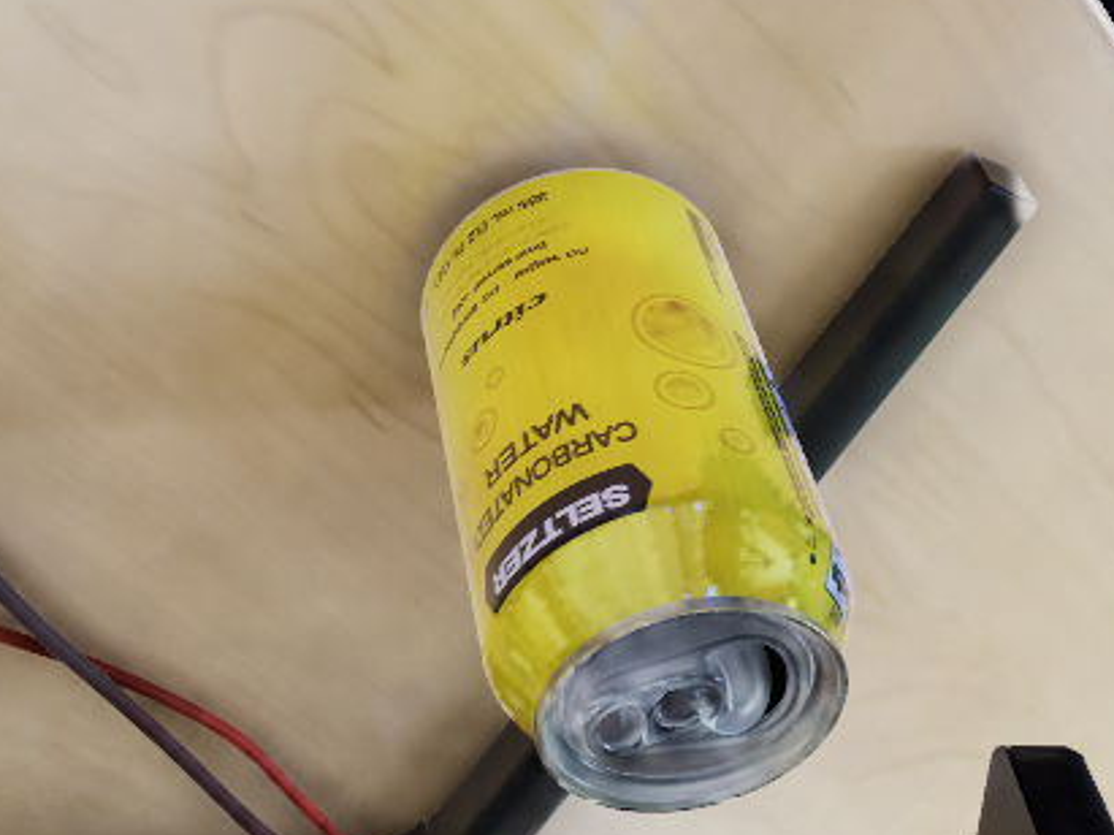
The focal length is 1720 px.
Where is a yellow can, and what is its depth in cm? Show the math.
Location: (567, 286)
Edge pixels: (498, 195), (736, 796)
Apparent span = sqrt((736 - 498)^2 + (796 - 195)^2) = 646 px
True span ≈ 12.7 cm
Distance from the camera = focal length * true span / apparent span = 1720 * 12.7 / 646 = 33.8 cm
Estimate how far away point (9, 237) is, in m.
0.347
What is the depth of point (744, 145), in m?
0.356
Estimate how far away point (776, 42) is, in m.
0.340
